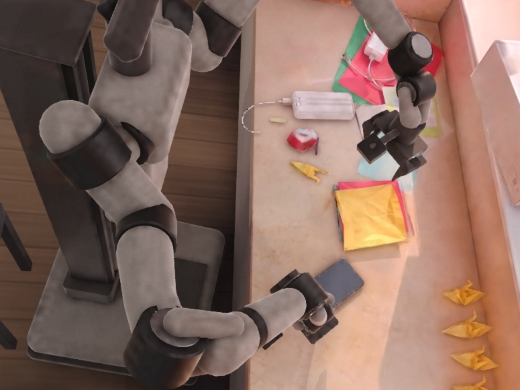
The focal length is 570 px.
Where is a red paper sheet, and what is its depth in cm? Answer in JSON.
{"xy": [359, 83], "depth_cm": 149.9}
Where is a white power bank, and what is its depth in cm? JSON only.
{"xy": [326, 103], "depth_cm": 141.0}
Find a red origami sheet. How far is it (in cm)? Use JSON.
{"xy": [368, 184], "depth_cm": 136.5}
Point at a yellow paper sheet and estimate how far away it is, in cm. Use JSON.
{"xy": [376, 212], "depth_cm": 133.3}
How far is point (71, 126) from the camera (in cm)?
74.9
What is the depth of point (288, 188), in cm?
131.7
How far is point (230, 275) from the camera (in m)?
1.994
